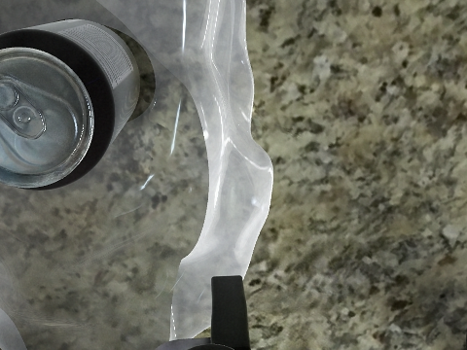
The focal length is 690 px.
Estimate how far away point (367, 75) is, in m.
0.381
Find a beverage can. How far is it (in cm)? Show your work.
Position in the image: (66, 90)
Edge pixels: (31, 27), (63, 186)
Apparent span = sqrt((63 - 31)**2 + (186 - 27)**2) = 162 px
Actual span ~ 6.4 cm
Distance = focal length * actual span / apparent span = 690 * 6.4 / 162 = 27.3 cm
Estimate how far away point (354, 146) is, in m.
0.391
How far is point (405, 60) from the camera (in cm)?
37.8
